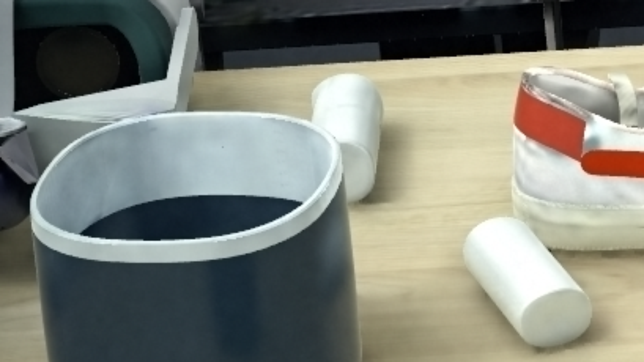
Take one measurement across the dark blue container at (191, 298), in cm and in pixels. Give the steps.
True size ≈ 13.9 cm
Edges: (39, 300), (354, 267)
Apparent size = √((354 − 39)² + (300 − 267)²) = 317 px
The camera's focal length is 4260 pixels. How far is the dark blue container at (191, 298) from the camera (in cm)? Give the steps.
Depth = focal length × true size ÷ apparent size = 4260 × 13.9 ÷ 317 = 186.8 cm
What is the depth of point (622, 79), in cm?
202.2
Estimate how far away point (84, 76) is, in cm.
213.8
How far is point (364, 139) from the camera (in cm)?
206.7
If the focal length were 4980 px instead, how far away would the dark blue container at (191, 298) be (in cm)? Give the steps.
Depth = focal length × true size ÷ apparent size = 4980 × 13.9 ÷ 317 = 218.4 cm
